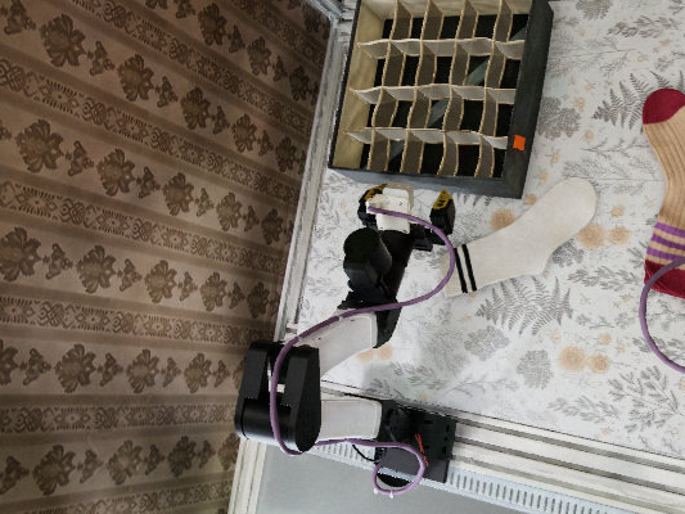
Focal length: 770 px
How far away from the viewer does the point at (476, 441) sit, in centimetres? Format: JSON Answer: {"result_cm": 125}
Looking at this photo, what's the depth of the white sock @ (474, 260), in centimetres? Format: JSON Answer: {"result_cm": 128}
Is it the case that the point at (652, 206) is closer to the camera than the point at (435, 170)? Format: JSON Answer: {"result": true}
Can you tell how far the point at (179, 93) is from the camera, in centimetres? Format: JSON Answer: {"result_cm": 121}
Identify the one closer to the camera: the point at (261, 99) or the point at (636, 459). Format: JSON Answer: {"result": "point at (636, 459)"}
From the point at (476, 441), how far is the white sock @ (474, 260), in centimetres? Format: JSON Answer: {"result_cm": 30}
